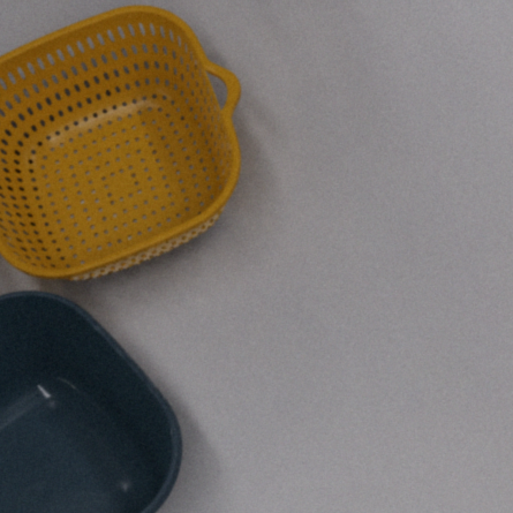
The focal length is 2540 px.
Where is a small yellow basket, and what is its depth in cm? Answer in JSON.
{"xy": [165, 234], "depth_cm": 129.6}
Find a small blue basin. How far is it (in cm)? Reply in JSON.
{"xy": [62, 435], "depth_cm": 133.4}
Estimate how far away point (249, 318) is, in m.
1.337
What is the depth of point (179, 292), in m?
1.350
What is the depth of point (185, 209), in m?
1.364
